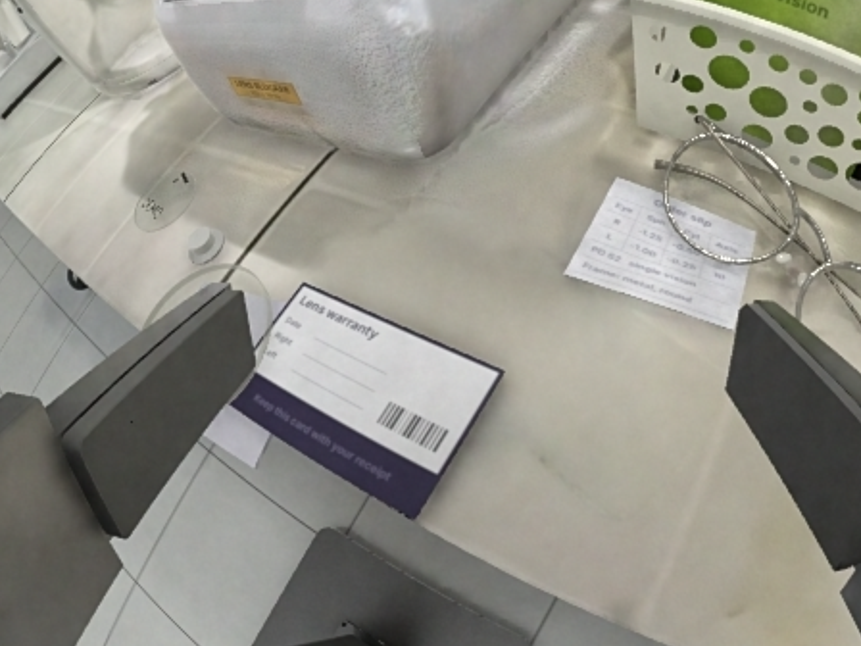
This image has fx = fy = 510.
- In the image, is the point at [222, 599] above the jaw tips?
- No.
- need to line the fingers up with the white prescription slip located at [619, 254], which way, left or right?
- Right.
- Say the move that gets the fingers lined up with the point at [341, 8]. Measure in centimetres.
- Left: 5.4 cm and up: 7.1 cm.
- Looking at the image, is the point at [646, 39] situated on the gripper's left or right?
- Right.
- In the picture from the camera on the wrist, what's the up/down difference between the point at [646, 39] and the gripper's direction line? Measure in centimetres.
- Up: 6.4 cm.
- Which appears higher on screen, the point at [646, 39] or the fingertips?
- The point at [646, 39].
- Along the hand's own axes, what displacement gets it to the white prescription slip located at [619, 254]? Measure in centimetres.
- Right: 4.6 cm, down: 2.1 cm and forward: 11.3 cm.
